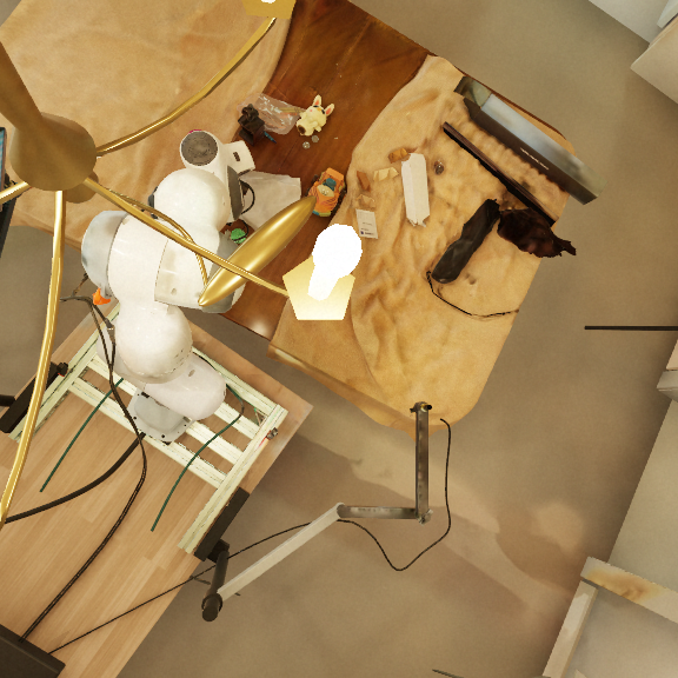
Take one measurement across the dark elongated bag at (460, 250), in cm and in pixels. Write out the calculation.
Actual span ~ 29.3 cm
Edge pixels: (437, 282), (496, 202)
Span in pixels = sqrt((496 - 437)**2 + (282 - 202)**2) = 99 px
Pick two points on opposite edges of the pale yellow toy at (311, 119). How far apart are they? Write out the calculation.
Actual span ~ 9.9 cm
Edge pixels: (301, 135), (321, 105)
Span in pixels = sqrt((321 - 301)**2 + (135 - 105)**2) = 36 px
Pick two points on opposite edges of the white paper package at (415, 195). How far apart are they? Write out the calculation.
Actual span ~ 19.8 cm
Edge pixels: (412, 153), (418, 225)
Span in pixels = sqrt((418 - 412)**2 + (225 - 153)**2) = 72 px
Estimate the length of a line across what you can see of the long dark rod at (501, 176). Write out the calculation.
Actual span ~ 43.7 cm
Edge pixels: (442, 126), (555, 222)
Span in pixels = sqrt((555 - 442)**2 + (222 - 126)**2) = 148 px
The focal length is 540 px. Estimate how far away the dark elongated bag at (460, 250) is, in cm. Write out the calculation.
Distance from the camera = focal length * actual span / span in pixels = 540 * 29.3 / 99 = 159.8 cm
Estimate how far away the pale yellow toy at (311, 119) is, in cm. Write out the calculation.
Distance from the camera = focal length * actual span / span in pixels = 540 * 9.9 / 36 = 148.5 cm
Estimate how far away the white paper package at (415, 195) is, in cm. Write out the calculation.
Distance from the camera = focal length * actual span / span in pixels = 540 * 19.8 / 72 = 148.5 cm
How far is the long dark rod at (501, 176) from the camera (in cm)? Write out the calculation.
Distance from the camera = focal length * actual span / span in pixels = 540 * 43.7 / 148 = 159.4 cm
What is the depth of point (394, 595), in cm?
210.6
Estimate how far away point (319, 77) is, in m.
1.551
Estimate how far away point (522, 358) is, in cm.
235.9
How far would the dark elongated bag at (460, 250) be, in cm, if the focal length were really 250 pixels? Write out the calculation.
Distance from the camera = focal length * actual span / span in pixels = 250 * 29.3 / 99 = 74.0 cm
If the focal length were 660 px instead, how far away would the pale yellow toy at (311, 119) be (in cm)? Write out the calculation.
Distance from the camera = focal length * actual span / span in pixels = 660 * 9.9 / 36 = 181.5 cm
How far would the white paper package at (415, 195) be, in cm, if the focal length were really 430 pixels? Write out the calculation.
Distance from the camera = focal length * actual span / span in pixels = 430 * 19.8 / 72 = 118.2 cm
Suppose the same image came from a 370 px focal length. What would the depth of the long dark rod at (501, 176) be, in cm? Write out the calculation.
Distance from the camera = focal length * actual span / span in pixels = 370 * 43.7 / 148 = 109.3 cm
